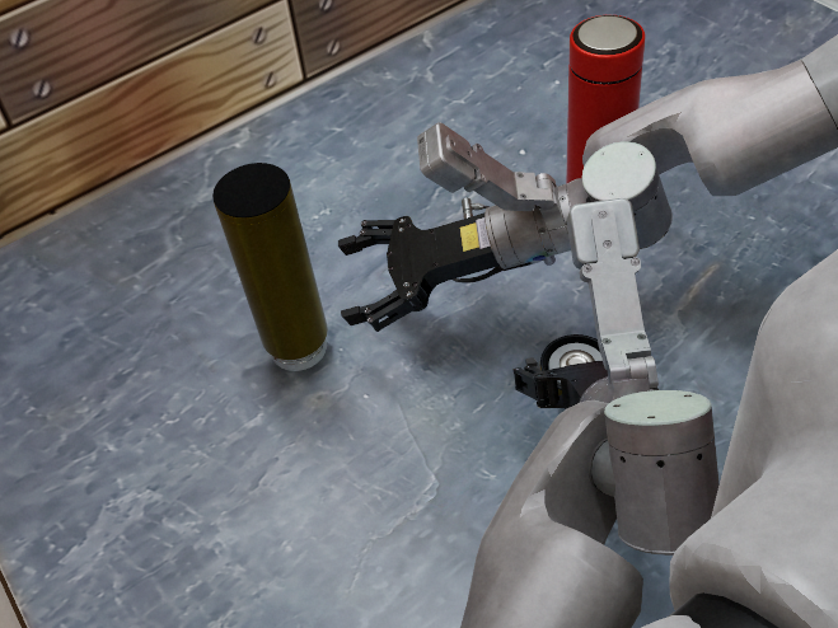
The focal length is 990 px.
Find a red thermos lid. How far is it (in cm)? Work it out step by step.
Pixel: (591, 38)
Endpoints: (570, 49), (644, 49)
Apparent size = 644 - 570 = 74 px
Real size: about 6.4 cm
Depth = focal length * real size / apparent size = 990 * 6.4 / 74 = 85.6 cm
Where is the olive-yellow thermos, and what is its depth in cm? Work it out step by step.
Pixel: (260, 202)
Endpoints: (240, 278), (308, 255)
Apparent size = sqrt((308 - 240)^2 + (278 - 255)^2) = 72 px
Real size: about 6.3 cm
Depth = focal length * real size / apparent size = 990 * 6.3 / 72 = 86.6 cm
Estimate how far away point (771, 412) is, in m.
0.349
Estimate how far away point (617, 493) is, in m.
0.577
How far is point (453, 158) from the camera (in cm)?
76.6
